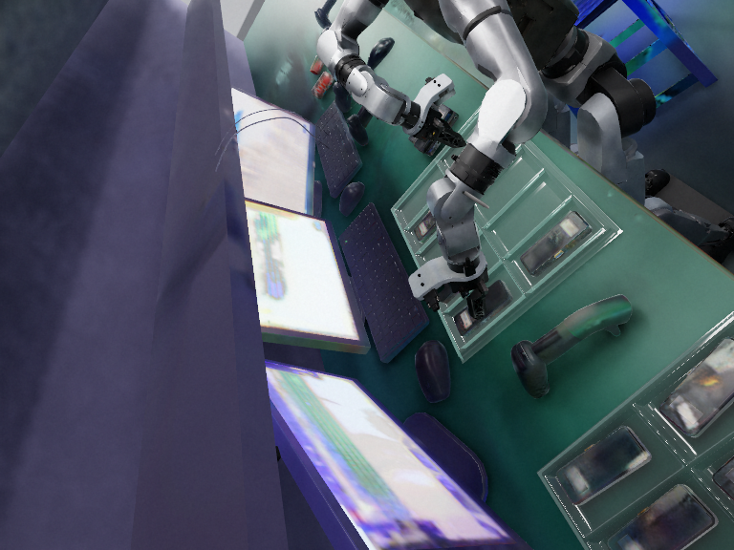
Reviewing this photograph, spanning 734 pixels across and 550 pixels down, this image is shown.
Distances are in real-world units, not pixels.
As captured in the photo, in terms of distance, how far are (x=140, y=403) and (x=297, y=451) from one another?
1.238ft

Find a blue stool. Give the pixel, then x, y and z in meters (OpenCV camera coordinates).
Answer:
(671, 39), at (0.845, -0.654, 1.280)

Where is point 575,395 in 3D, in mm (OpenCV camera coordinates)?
(291, 168, 641)

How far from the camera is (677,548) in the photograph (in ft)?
1.601

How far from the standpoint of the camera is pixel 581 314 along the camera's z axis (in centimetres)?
60.4

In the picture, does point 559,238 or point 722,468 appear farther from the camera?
point 559,238

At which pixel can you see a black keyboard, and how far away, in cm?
[368,253], 112.7 cm

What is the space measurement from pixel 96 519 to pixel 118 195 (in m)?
0.786

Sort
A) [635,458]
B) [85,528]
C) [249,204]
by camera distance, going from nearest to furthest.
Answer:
[635,458]
[85,528]
[249,204]

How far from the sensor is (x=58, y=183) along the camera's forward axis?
1.035 m

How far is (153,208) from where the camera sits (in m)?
1.186

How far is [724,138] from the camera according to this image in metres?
1.300

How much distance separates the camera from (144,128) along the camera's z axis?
1.468m

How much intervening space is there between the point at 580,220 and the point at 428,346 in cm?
33.6

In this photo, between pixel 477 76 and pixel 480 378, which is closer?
pixel 480 378

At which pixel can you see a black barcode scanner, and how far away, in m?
(356,120), 1.305 m

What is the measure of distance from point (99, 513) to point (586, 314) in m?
0.698

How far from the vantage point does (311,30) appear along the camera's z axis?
2.137 metres

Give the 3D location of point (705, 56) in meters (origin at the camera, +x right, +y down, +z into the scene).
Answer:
(1.044, -0.673, 1.420)

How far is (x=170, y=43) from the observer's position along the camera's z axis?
2251 mm
